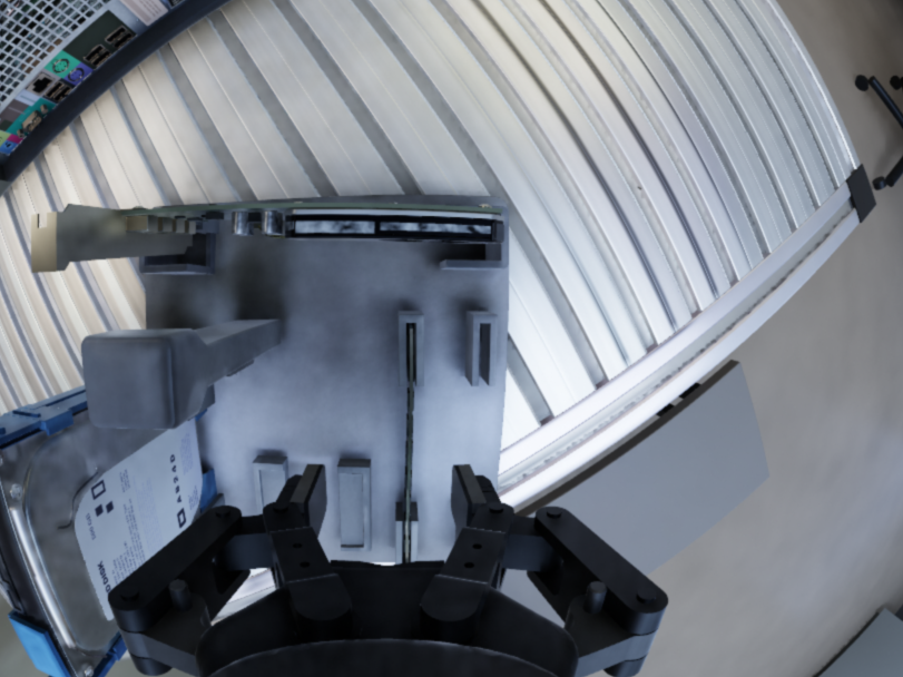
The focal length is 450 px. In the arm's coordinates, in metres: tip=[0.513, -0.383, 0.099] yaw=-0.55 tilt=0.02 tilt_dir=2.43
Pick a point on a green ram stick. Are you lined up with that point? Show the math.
Green ram stick: at (409, 424)
Going straight down, the gripper lands at: (391, 434)
Error right in the picture ≈ 0.009 m
Error up in the picture ≈ 0.016 m
Picture right, in the arm's axes = (cos(yaw), sin(yaw)) = (cos(-0.55), sin(-0.55)) = (0.853, -0.523)
Picture up, in the arm's axes = (-sin(yaw), cos(yaw)) = (0.523, 0.853)
Move = error right × picture right + error up × picture up = 0.009 × (0.853, -0.523) + 0.016 × (0.523, 0.853) = (0.016, 0.009) m
Goal = tip + move = (0.513, -0.383) + (0.016, 0.009) = (0.529, -0.374) m
Length of the move = √(0.016² + 0.009²) = 0.018 m
Lined up (within 0.02 m)? 0.018 < 0.02, so yes
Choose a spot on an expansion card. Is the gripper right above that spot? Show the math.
Expansion card: at (158, 237)
Going straight down, the gripper lands at: (391, 434)
Error right in the picture ≈ -0.106 m
Error up in the picture ≈ 0.106 m
Picture right, in the arm's axes = (cos(yaw), sin(yaw)) = (cos(-0.55), sin(-0.55)) = (0.853, -0.523)
Picture up, in the arm's axes = (-sin(yaw), cos(yaw)) = (0.523, 0.853)
Move = error right × picture right + error up × picture up = -0.106 × (0.853, -0.523) + 0.106 × (0.523, 0.853) = (-0.035, 0.146) m
Goal = tip + move = (0.513, -0.383) + (-0.035, 0.146) = (0.478, -0.237) m
Length of the move = √((-0.035)² + 0.146²) = 0.150 m
Lined up (within 0.02 m)? 0.150 ≥ 0.02, so no
